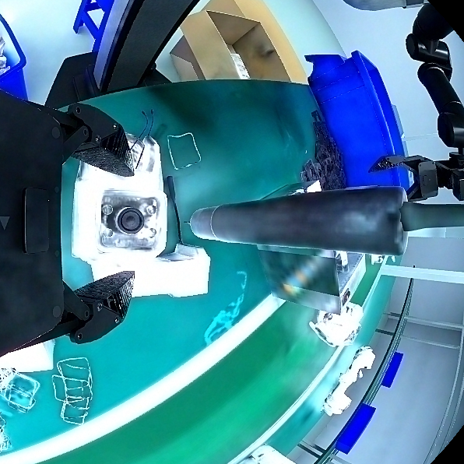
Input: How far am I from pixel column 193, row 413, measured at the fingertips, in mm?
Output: approx 388 mm
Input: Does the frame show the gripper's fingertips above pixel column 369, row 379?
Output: Yes.
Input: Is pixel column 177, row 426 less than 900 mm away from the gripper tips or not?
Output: yes
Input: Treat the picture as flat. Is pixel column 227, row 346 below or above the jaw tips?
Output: Pixel column 227, row 346 appears below the jaw tips in the picture.
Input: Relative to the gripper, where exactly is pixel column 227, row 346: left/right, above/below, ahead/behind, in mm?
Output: You'd move 84 mm to the right, 220 mm down and 171 mm forward.
